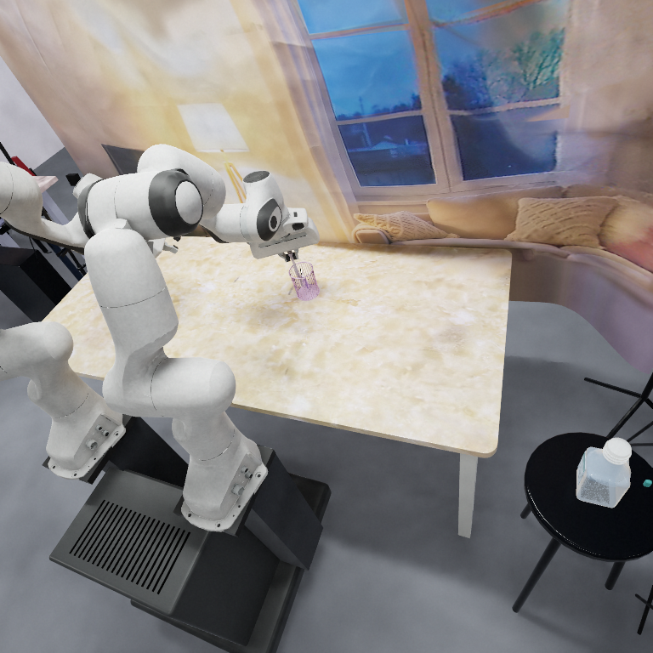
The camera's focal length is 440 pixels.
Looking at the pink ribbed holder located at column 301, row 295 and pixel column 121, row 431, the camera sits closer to pixel column 121, row 431.
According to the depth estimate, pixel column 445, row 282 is 134 cm from the camera.
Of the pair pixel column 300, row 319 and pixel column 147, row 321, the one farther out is pixel column 300, row 319.
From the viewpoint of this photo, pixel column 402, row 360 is 119 cm away.
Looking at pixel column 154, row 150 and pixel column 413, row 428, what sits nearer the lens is pixel column 154, row 150.
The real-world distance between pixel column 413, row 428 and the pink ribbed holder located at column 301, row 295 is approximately 57 cm.
